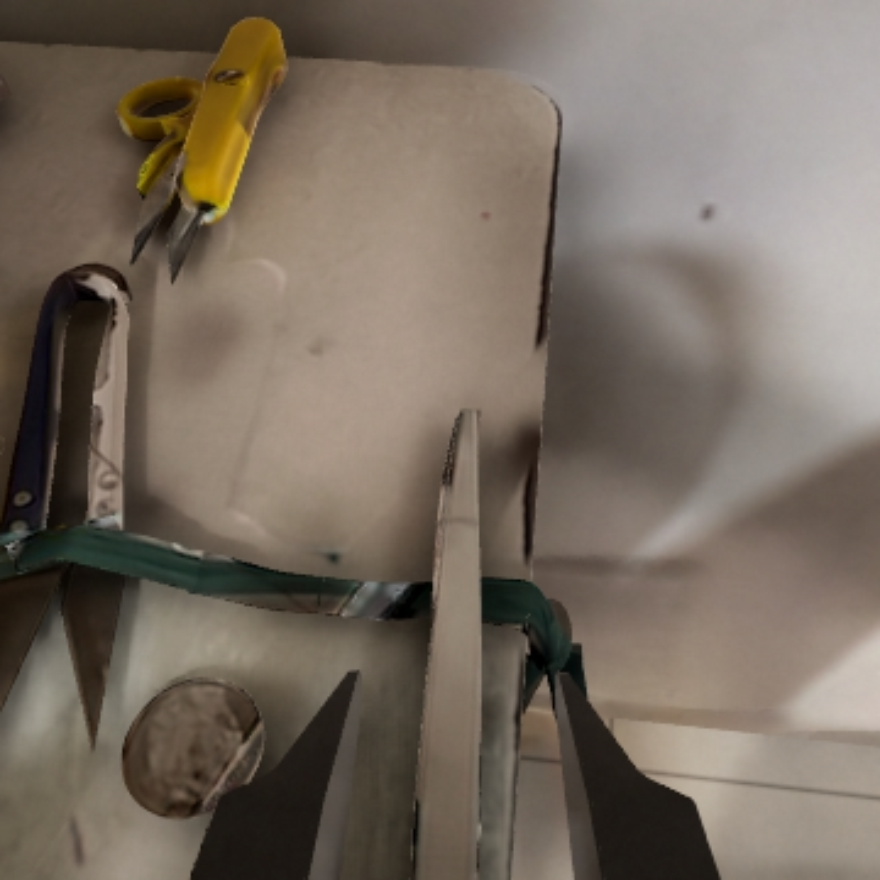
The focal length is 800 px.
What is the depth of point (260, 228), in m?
0.220
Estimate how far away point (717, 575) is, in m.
0.602
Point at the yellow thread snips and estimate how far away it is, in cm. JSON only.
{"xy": [213, 123], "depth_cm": 22.4}
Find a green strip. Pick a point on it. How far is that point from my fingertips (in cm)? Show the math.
Where the fingertips would meet: at (458, 680), depth ≈ 12.9 cm
Green strip: at (125, 546), depth ≈ 14.6 cm
Forward = object depth - fingertip depth = 14.6 - 12.9 = 1.7 cm
Right of the fingertips ≈ -6.0 cm
Down from the fingertips ≈ -2.0 cm
Distance = √(forward² + right² + down²) = √(1.7² + (-6.0)² + (-2.0)²) = 6.5 cm
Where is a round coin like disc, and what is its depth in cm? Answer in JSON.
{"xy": [160, 763], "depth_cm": 12.7}
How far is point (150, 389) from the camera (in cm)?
18.2
